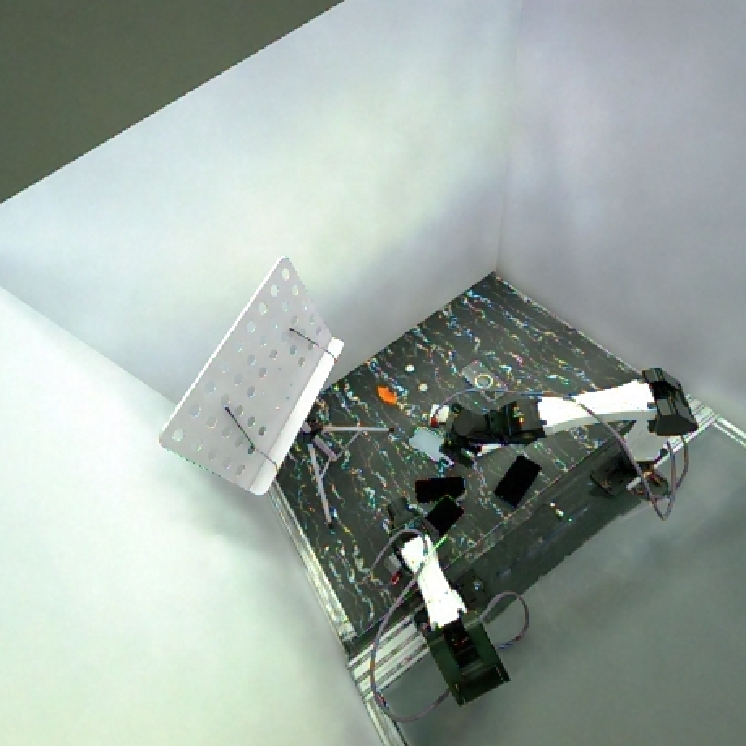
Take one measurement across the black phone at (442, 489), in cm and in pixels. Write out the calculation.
Real size: about 14.4 cm
Opposite edges: (415, 492), (465, 487)
Apparent size = sqrt((465 - 415)^2 + (492 - 487)^2) = 50 px
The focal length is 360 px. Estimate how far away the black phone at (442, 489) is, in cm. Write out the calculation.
Depth = focal length * real size / apparent size = 360 * 14.4 / 50 = 103.7 cm
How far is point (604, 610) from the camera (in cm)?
85.6
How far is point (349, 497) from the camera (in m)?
1.132
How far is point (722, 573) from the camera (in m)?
0.836
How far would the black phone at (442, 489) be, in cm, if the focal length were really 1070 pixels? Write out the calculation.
Depth = focal length * real size / apparent size = 1070 * 14.4 / 50 = 308.2 cm
